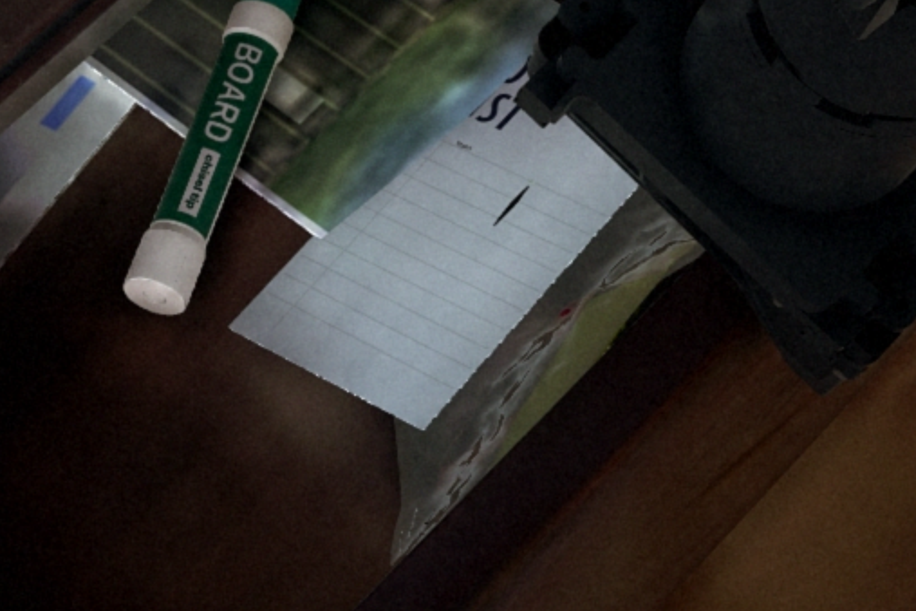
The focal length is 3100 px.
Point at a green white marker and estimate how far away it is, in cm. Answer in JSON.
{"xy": [210, 154], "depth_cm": 82.9}
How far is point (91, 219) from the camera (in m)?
0.84
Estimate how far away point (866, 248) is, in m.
0.65
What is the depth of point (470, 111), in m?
0.85
